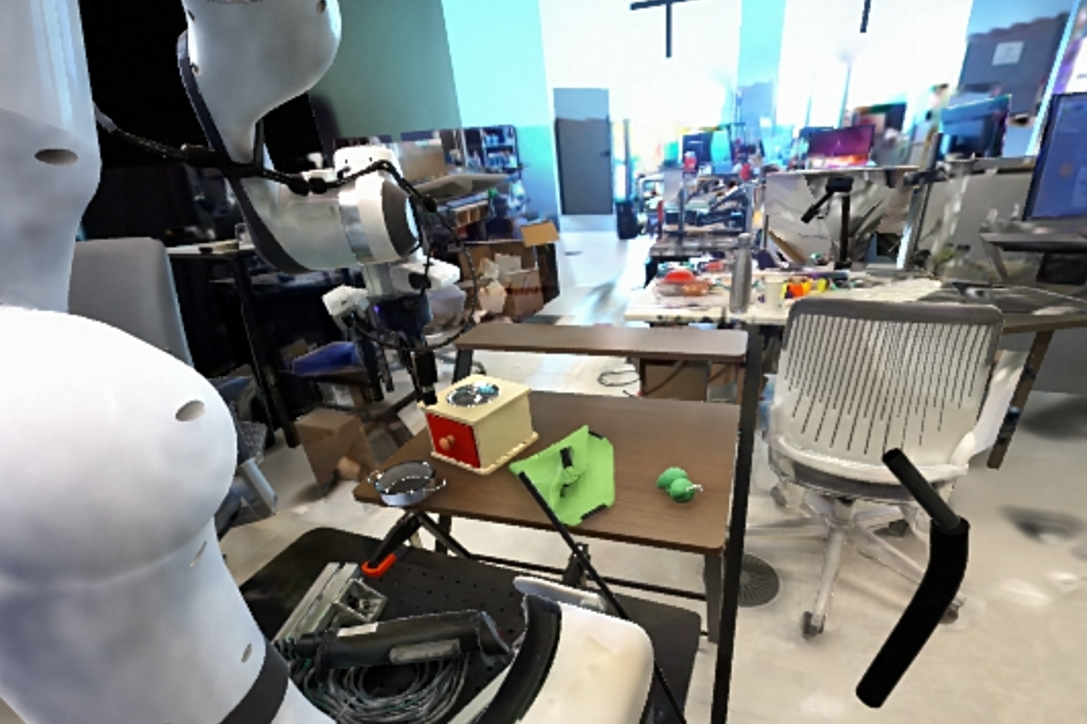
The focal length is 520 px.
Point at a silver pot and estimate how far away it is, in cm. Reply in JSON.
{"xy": [419, 473], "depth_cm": 91.7}
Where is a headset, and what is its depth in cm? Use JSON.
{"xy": [577, 704], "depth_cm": 36.4}
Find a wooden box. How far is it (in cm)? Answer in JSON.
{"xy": [458, 440], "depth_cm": 91.0}
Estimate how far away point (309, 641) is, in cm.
51.9
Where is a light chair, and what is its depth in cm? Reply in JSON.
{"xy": [822, 408], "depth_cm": 124.0}
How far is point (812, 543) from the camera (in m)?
1.702
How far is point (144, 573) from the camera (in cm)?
22.7
